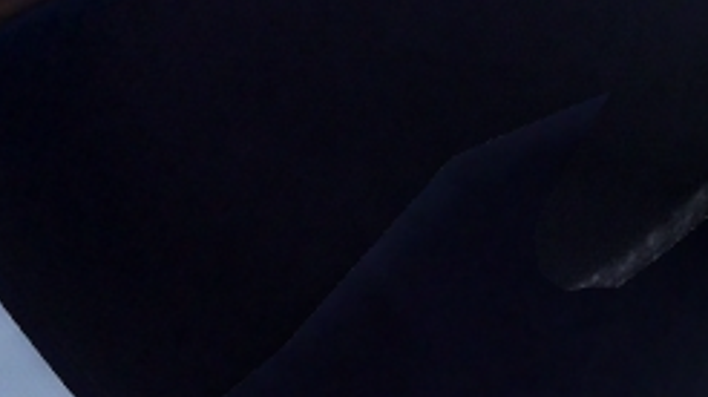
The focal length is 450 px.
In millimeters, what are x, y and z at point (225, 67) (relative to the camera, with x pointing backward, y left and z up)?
(-176, 44, 50)

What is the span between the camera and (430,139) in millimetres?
170

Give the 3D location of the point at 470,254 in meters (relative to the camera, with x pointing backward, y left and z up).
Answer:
(-0.173, -0.048, -0.021)

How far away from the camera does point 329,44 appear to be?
6.68 inches

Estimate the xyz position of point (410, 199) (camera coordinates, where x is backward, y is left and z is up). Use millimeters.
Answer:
(-174, -24, 0)

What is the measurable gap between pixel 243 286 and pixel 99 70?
95 millimetres

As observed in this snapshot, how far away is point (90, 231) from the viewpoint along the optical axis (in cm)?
19.4

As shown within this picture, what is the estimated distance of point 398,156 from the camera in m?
0.17

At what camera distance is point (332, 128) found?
0.17m

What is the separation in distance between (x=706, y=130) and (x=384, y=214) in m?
0.13

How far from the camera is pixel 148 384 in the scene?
0.21m

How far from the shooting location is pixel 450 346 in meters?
0.18

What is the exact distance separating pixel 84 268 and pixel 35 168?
41mm

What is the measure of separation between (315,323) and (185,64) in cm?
10.8

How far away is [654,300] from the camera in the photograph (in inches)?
6.60

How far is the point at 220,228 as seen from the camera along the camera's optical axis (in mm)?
185
